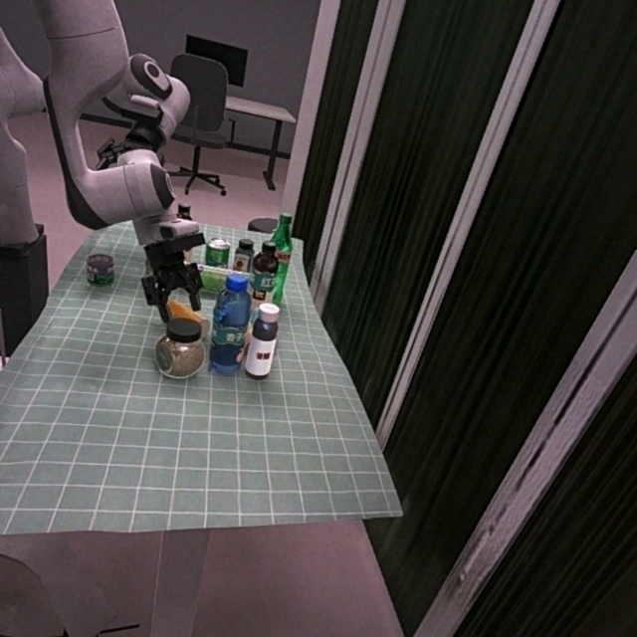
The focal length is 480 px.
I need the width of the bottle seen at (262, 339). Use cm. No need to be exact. Around 5 centimetres, I'd say.
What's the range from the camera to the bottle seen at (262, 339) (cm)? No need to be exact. 90 centimetres from the camera.
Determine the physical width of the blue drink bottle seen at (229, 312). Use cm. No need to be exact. My estimate is 6 centimetres.
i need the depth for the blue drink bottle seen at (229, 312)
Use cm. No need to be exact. The depth is 87 centimetres.
